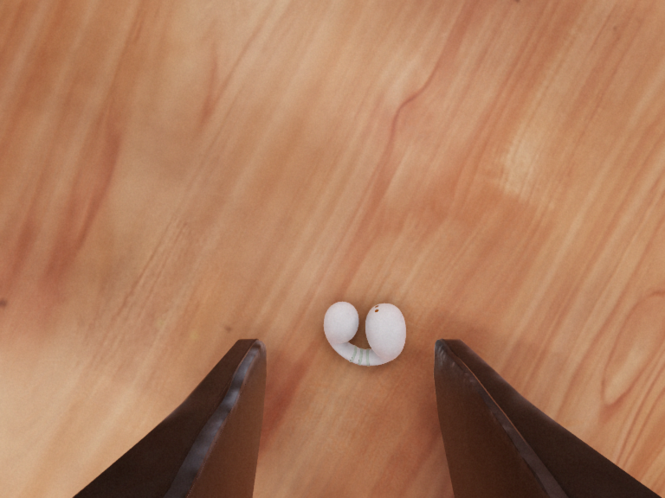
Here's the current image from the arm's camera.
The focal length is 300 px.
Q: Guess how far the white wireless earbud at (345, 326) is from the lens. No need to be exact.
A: 4in
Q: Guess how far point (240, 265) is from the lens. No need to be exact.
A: 4in
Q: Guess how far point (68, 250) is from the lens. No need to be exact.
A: 4in
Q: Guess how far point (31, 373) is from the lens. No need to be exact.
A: 4in
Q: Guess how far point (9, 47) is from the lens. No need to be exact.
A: 4in
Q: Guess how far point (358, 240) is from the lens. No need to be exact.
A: 4in
